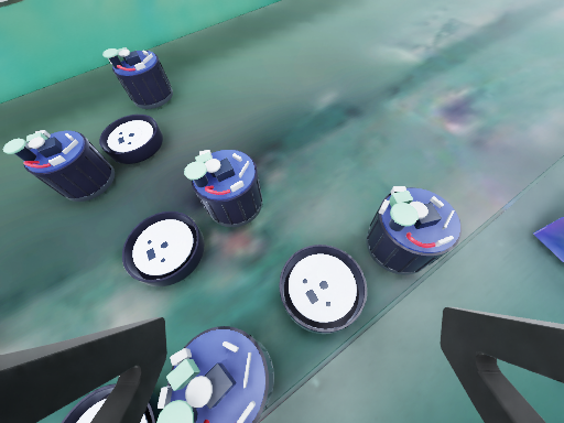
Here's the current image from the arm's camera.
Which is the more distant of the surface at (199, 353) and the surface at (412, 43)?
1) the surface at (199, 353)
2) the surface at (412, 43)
2

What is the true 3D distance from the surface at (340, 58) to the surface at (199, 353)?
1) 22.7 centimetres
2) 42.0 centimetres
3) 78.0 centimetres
2

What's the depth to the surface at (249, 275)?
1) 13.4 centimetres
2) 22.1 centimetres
2

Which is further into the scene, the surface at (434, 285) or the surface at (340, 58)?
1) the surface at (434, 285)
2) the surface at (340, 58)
2

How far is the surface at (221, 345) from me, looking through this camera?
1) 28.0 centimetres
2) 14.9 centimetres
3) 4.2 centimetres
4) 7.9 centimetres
2

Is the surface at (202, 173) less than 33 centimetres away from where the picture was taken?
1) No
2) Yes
2

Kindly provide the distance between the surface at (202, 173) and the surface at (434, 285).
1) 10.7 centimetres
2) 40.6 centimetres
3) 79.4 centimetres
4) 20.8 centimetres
4

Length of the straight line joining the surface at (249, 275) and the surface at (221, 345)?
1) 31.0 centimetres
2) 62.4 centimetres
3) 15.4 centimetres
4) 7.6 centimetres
4

